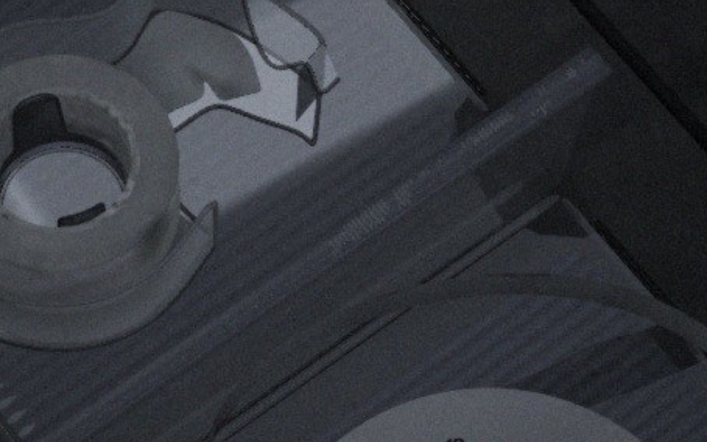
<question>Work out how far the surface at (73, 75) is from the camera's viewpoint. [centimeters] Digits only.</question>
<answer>55</answer>
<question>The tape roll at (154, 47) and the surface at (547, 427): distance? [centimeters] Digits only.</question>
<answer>12</answer>
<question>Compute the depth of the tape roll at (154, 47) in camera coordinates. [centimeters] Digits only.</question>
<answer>58</answer>
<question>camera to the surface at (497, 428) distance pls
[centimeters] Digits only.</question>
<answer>51</answer>
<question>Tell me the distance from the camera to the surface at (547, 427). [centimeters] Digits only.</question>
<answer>51</answer>
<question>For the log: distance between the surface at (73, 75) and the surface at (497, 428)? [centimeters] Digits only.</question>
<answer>11</answer>
